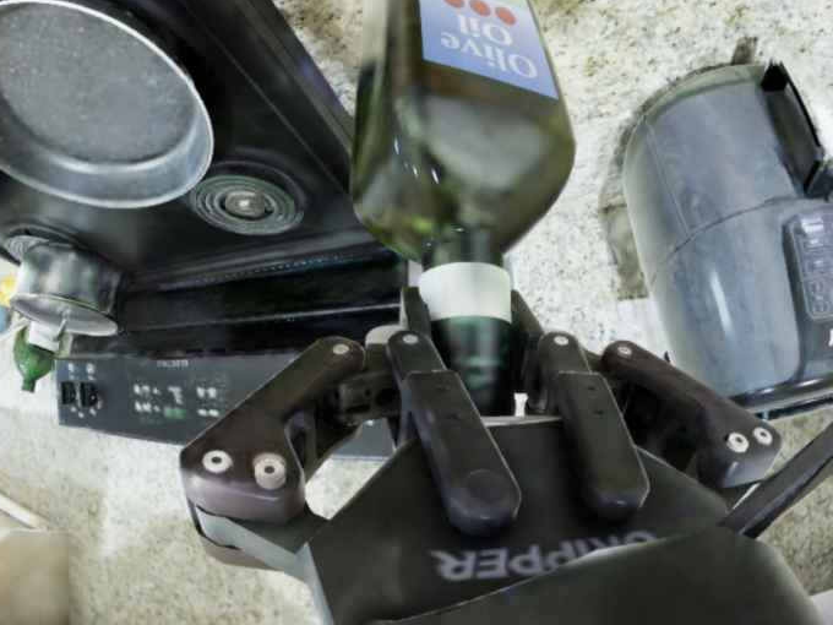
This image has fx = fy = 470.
Is the black frying pan at pixel (119, 87) positioned to the left or right of the gripper in this frame? Return JSON. Answer: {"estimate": "left"}
wrist cam says up or down from the gripper's centerline for the black frying pan at pixel (119, 87)? Return JSON. Answer: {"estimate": "up"}
How far ahead of the fingertips, in the direction they point, is the black frying pan at pixel (119, 87)? I need it in cm. Return JSON. Answer: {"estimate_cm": 22.8}
